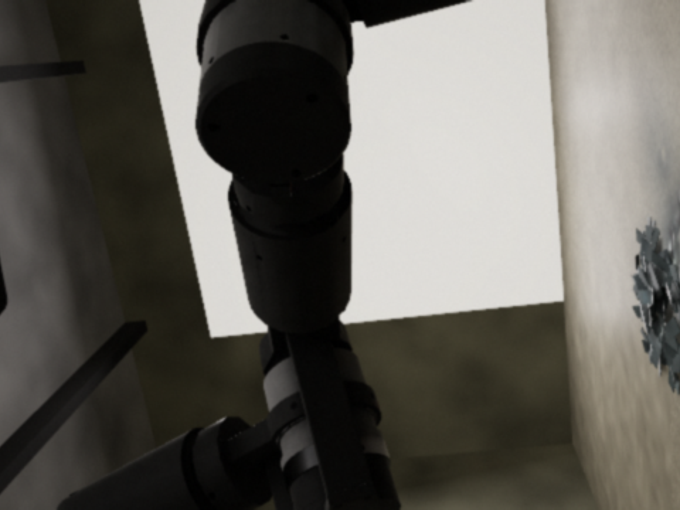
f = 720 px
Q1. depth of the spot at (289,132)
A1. 276 millimeters.

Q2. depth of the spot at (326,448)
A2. 424 millimeters.

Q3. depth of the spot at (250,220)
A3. 375 millimeters.

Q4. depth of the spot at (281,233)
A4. 370 millimeters.

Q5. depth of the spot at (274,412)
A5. 469 millimeters.

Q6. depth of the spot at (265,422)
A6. 480 millimeters.

